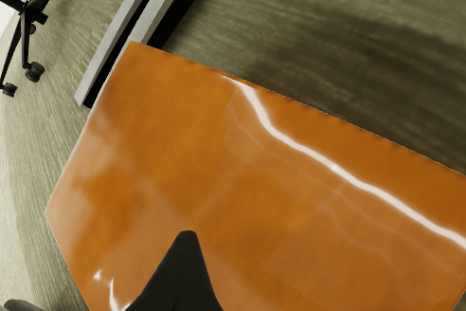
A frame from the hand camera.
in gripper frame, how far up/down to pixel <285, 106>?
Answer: down: 1.3 cm
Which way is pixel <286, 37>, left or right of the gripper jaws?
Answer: right
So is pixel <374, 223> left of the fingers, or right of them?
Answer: right
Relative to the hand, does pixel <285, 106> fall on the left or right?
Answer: right
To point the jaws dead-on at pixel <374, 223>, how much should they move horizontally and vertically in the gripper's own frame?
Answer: right: 9.2 cm; down: 3.9 cm
